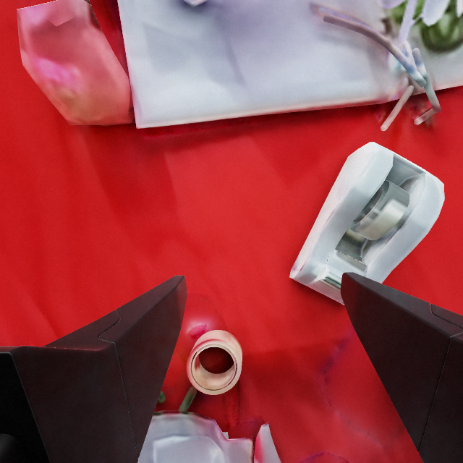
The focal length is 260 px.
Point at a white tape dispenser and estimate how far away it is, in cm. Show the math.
Position in the image: (380, 226)
Edge pixels: (335, 300), (406, 159)
Apparent size = √((406 - 335)² + (300 - 159)²) = 158 px
True size ≈ 9.7 cm
Depth = focal length · true size / apparent size = 260 · 9.7 / 158 = 16.0 cm
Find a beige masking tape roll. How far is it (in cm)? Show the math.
Position in the image: (194, 375)
Edge pixels: (187, 362), (241, 362)
Apparent size = 241 - 187 = 54 px
True size ≈ 3.5 cm
Depth = focal length · true size / apparent size = 260 · 3.5 / 54 = 16.9 cm
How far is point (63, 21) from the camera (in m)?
0.131
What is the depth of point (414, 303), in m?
0.076
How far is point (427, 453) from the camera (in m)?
0.067
